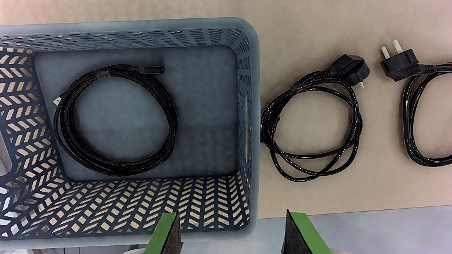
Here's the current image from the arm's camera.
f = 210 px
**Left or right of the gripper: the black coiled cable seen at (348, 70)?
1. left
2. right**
2

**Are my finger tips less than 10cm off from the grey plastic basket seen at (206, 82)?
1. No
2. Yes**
1

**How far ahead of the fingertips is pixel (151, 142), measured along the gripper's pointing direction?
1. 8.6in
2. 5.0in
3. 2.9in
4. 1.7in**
1

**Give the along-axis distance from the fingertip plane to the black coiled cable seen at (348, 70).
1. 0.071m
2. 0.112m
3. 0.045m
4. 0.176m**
4

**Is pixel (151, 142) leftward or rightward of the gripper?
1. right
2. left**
2

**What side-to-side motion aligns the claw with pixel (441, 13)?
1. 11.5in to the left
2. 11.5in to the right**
2

